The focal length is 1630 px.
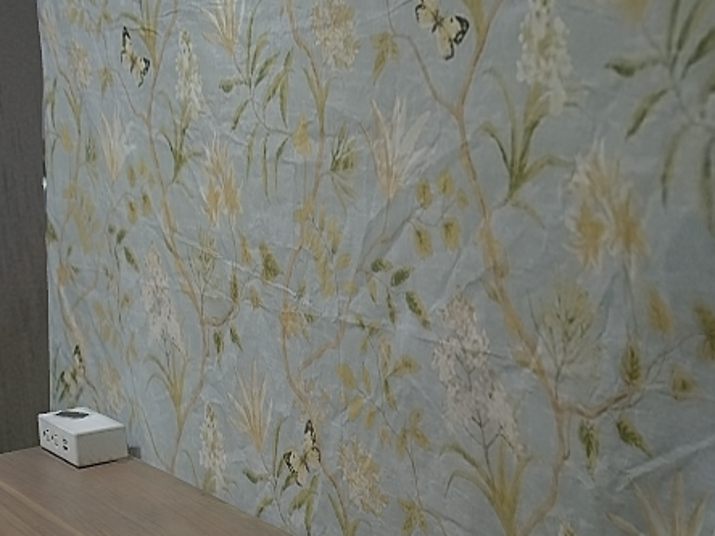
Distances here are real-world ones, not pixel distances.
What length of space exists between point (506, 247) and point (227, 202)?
0.542 m

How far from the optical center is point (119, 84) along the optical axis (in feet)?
6.723

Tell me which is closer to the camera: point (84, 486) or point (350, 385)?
point (350, 385)

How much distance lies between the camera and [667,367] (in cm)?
120.6

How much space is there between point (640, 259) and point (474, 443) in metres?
0.298

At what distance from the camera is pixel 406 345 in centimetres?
151.7

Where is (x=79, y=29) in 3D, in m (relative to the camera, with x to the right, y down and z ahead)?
(-0.363, -0.312, 2.133)

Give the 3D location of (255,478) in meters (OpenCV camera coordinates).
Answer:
(-0.115, 0.238, 1.833)

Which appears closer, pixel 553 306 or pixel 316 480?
pixel 553 306

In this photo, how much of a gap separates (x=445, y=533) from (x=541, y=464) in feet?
0.596

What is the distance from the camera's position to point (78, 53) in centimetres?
215.3

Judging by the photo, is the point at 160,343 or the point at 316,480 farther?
the point at 160,343

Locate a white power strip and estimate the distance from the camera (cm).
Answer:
(74, 432), 208.8 cm

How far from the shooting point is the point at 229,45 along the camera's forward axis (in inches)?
70.16

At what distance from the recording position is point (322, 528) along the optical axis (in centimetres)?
170.3

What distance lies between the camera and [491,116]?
135.9 centimetres

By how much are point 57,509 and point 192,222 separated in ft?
1.236

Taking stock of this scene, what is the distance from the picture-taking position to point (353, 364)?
1.614 meters
